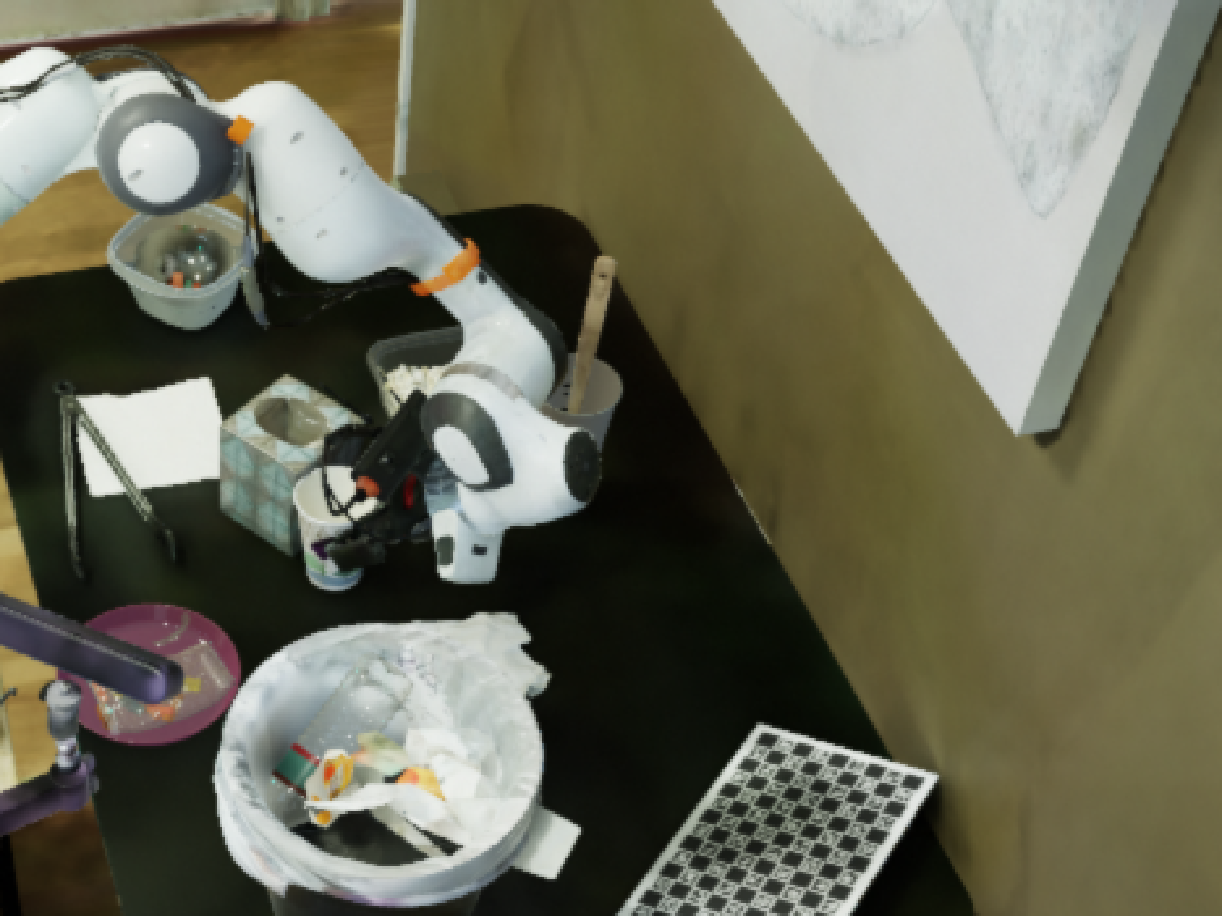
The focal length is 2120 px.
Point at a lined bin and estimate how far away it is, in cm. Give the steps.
Position in the image: (249, 757)
Edges: (219, 750), (541, 779)
Apparent span = √((541 − 219)² + (779 − 750)²) = 323 px
Actual span ≈ 27.3 cm
Distance = focal length × actual span / apparent span = 2120 × 27.3 / 323 = 179.2 cm
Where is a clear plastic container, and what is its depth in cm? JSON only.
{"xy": [119, 255], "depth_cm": 253.4}
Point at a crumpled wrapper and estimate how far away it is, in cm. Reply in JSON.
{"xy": [338, 768], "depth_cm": 182.1}
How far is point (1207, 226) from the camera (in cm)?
154.1
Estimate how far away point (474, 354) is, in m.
2.02
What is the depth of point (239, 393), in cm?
249.0
